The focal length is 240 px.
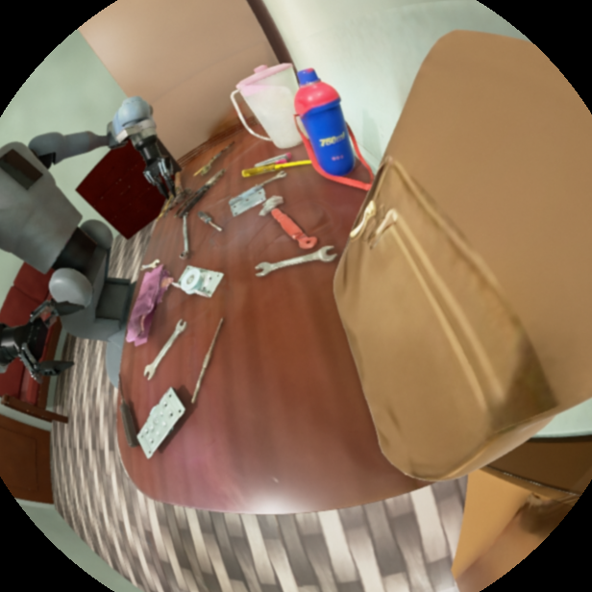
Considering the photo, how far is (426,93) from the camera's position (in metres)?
0.11

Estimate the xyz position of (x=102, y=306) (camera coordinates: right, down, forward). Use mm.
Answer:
(-689, 35, 656)

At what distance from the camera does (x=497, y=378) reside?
0.08 metres

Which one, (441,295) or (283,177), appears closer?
(441,295)

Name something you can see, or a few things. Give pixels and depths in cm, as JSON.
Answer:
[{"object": "purple cloth", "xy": [159, 282], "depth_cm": 47.3}, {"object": "blue bottle", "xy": [333, 148], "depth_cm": 36.8}, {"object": "white plastic container", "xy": [281, 92], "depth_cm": 43.7}]

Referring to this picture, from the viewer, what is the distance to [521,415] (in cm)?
6.7

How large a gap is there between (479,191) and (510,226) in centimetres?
2.7

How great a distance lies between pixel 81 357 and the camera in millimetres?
1409

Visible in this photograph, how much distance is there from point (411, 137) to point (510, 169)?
88 mm

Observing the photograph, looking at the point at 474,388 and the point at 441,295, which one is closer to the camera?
the point at 474,388

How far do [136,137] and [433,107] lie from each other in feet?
2.23

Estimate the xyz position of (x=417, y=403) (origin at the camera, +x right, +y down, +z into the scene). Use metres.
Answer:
(0.081, 0.071, 0.134)

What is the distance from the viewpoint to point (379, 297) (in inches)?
7.10

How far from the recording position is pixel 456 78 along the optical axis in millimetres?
79

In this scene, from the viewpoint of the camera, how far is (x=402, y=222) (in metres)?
0.16

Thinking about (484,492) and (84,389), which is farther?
(84,389)

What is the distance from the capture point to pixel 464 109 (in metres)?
0.09

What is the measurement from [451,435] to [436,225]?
0.13 m
